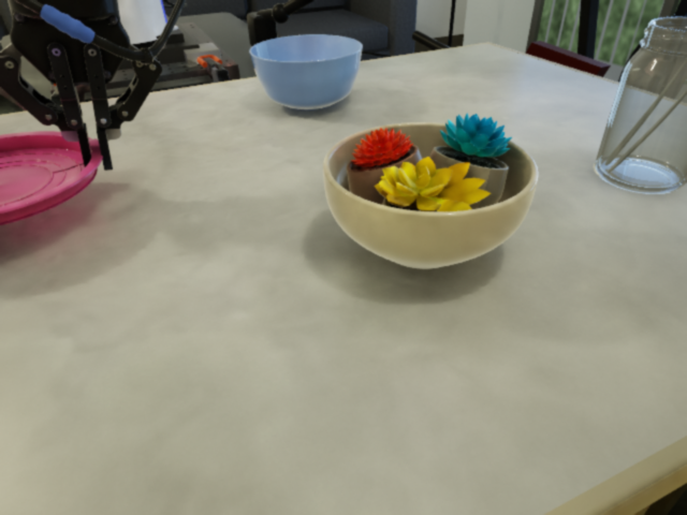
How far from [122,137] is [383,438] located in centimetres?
51.2

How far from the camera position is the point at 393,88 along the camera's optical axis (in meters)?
0.719

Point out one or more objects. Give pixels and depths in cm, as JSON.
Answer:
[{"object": "blue bowl", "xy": [297, 83], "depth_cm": 59.2}]

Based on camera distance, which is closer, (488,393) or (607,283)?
(488,393)

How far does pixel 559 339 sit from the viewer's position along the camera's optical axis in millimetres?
301

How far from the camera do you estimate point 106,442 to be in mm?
251

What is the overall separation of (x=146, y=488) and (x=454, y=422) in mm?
158

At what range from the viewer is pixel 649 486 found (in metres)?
0.227

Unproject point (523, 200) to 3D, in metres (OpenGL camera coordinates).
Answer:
(0.114, 0.036, -0.303)

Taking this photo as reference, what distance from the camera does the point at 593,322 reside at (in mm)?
312

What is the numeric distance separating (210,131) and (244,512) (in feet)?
1.589

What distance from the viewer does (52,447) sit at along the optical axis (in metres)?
0.250

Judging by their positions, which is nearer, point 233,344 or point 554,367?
point 554,367

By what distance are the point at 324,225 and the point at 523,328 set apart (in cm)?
18.5

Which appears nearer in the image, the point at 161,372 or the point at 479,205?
the point at 161,372

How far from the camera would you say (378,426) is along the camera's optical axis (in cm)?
25.5

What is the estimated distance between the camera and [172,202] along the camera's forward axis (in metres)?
0.457

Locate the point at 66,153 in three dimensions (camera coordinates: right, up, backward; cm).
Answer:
(-27.1, 10.1, -46.8)
